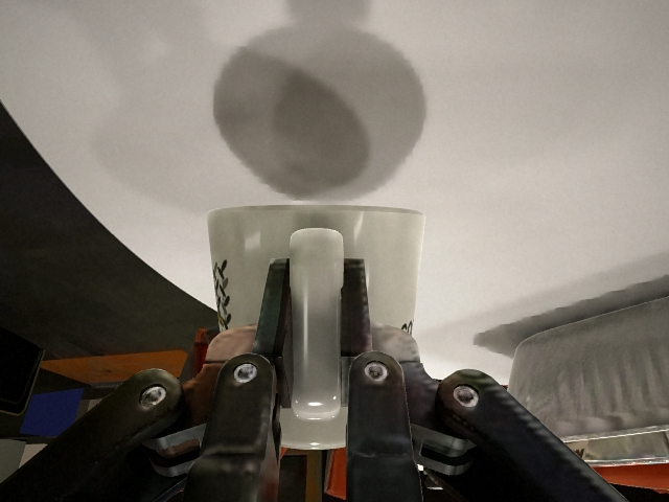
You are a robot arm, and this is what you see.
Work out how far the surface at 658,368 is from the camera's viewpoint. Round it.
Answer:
13in
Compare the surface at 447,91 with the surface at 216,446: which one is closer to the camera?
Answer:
The surface at 216,446
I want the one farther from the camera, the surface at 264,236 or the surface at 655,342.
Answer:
The surface at 655,342
